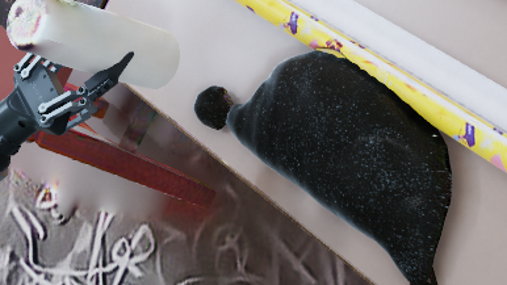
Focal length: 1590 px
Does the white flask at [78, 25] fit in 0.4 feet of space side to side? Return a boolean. true
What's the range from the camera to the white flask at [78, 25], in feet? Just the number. 5
